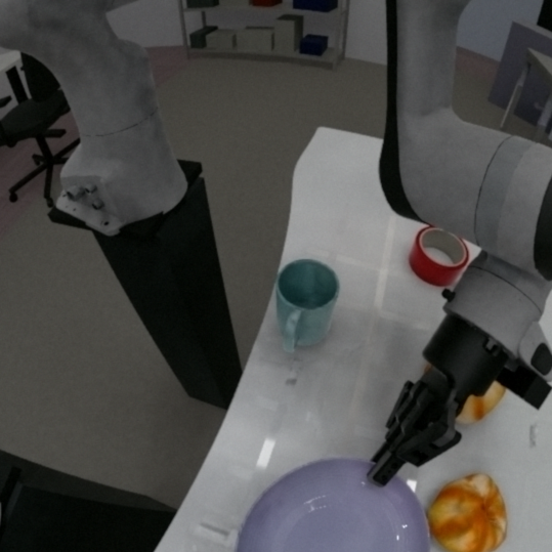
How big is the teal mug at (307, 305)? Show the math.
Physical span ≈ 11.3 cm
Edges: (307, 259), (307, 345)
Span in the image = 345 − 259 = 86 px
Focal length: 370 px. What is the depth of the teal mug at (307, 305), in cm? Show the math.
Depth = focal length × physical span ÷ span in the image = 370 × 11.3 ÷ 86 = 48.6 cm
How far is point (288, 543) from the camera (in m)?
0.31
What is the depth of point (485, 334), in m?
0.28
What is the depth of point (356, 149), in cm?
75.7
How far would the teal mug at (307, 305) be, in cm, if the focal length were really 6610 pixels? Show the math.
Depth = focal length × physical span ÷ span in the image = 6610 × 11.3 ÷ 86 = 868.5 cm
